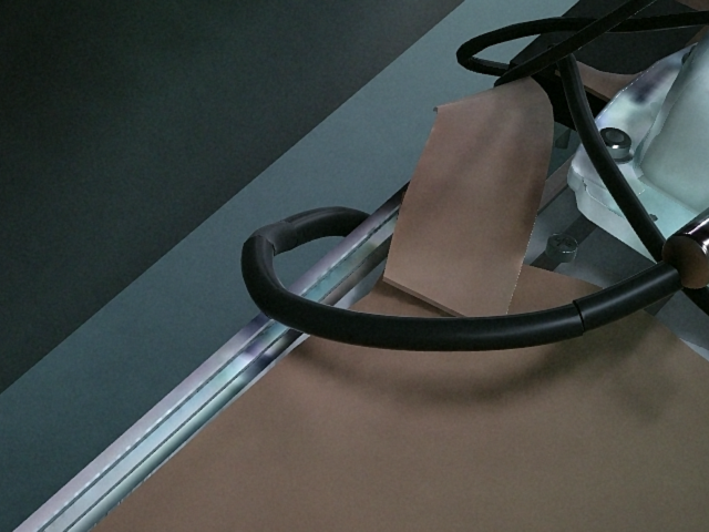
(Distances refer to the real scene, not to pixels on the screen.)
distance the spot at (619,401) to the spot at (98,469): 7.1 inches
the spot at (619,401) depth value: 36.6 inches
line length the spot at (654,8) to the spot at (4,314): 37.2 inches
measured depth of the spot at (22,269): 76.7 inches
